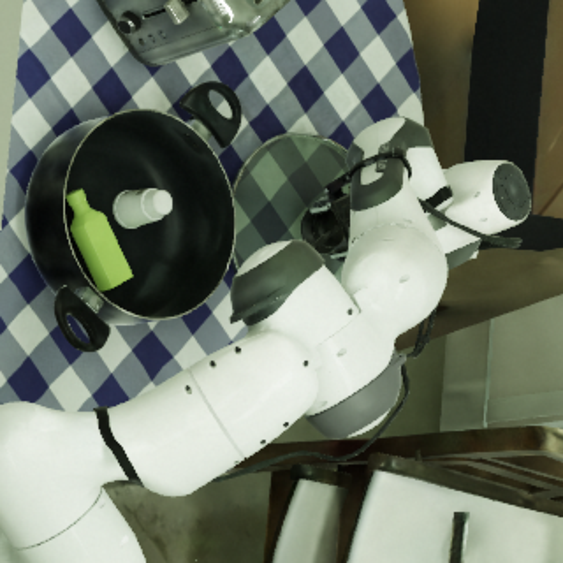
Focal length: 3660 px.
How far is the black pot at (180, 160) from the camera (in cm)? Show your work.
Actual size ≈ 24.8 cm
Opposite edges: (114, 114), (181, 316)
Size in the image = √((181 - 114)² + (316 - 114)²) = 213 px
Distance = focal length × actual size / size in the image = 3660 × 24.8 / 213 = 426.1 cm
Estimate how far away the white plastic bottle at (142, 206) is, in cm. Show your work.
Actual size ≈ 4.1 cm
Opposite edges: (141, 190), (144, 224)
Size in the image = √((144 - 141)² + (224 - 190)²) = 34 px
Distance = focal length × actual size / size in the image = 3660 × 4.1 / 34 = 441.4 cm
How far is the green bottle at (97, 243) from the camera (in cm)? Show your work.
Actual size ≈ 11.8 cm
Opposite edges: (73, 192), (116, 284)
Size in the image = √((116 - 73)² + (284 - 192)²) = 102 px
Distance = focal length × actual size / size in the image = 3660 × 11.8 / 102 = 423.4 cm
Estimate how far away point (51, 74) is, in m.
4.240
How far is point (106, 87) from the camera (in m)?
4.289
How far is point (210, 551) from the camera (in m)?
5.241
